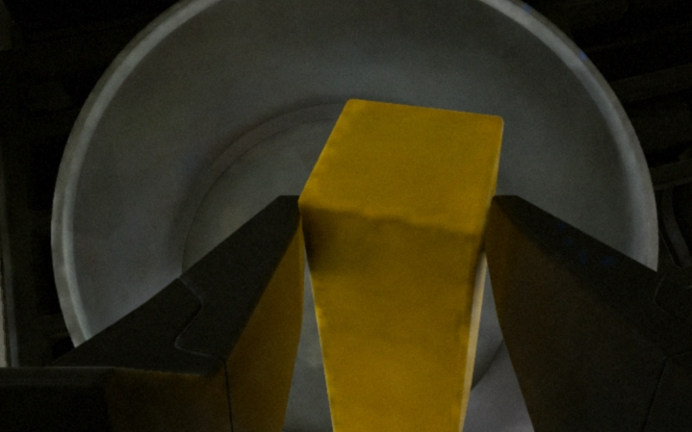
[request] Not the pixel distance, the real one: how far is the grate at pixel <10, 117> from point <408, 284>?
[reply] 28.9cm
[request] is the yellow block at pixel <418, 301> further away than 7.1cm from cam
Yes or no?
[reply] yes
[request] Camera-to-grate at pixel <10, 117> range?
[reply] 32.6cm
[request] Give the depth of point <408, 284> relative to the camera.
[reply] 10.3cm
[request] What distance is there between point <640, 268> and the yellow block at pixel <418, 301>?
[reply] 3.6cm
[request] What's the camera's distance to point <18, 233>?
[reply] 30.5cm
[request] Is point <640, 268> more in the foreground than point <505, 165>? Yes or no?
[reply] yes
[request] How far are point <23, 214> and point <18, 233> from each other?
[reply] 1.0cm
